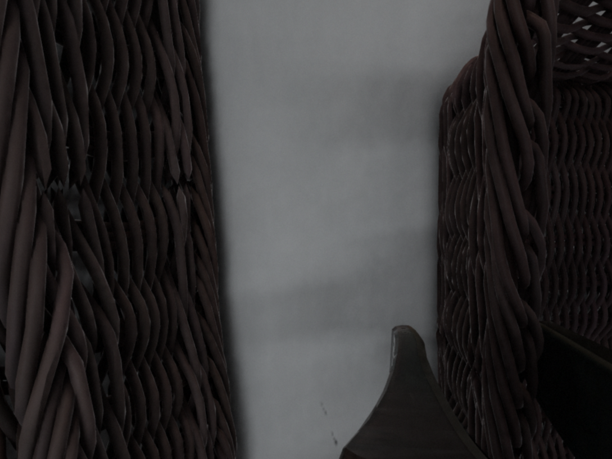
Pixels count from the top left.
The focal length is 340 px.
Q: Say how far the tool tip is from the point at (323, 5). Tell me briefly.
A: Around 144 millimetres, I'd say.
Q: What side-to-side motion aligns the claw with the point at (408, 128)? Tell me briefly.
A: Around 14 millimetres left.
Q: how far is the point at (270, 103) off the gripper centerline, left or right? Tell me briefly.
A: That's 74 millimetres left.
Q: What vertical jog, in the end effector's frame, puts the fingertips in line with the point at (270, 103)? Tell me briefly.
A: Go 80 millimetres up.
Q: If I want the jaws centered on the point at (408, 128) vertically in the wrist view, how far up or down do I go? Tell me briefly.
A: Move 71 millimetres up.
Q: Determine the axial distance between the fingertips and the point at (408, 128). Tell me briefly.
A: The point at (408, 128) is 67 millimetres ahead.
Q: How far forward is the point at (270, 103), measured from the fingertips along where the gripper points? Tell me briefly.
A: Around 48 millimetres to go.
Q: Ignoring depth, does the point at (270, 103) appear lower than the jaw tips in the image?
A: No.
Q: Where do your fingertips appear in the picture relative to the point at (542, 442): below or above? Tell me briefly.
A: In the picture, the fingertips are above the point at (542, 442).
